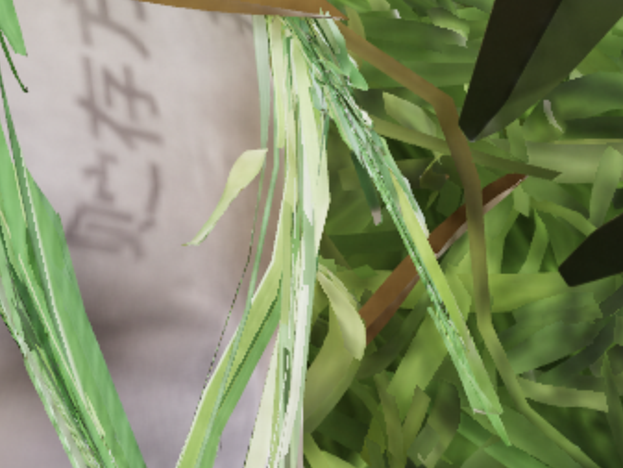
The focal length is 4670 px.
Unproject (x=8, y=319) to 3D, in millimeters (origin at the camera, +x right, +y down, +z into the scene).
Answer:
(-38, 11, 580)

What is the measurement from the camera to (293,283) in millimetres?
582

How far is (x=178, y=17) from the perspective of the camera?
62.4 centimetres

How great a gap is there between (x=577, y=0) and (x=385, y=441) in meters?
0.08

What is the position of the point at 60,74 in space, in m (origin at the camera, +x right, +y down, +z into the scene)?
(-0.033, -0.021, 0.607)

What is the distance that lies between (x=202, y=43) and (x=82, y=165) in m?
0.03

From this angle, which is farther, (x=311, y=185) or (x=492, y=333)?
(x=492, y=333)

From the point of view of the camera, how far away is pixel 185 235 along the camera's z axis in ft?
1.99

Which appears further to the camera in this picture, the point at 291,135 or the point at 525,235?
the point at 525,235

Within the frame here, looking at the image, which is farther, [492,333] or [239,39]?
[492,333]

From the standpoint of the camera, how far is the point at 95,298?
0.60m

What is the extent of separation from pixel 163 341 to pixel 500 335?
0.17 m

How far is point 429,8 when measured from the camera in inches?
34.26

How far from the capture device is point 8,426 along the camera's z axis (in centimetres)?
60.6

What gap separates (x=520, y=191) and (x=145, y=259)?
0.21 meters

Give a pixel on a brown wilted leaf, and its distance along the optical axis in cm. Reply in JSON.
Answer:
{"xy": [407, 270], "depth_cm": 76.2}

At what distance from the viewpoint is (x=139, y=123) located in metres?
0.61

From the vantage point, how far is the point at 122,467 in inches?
22.91
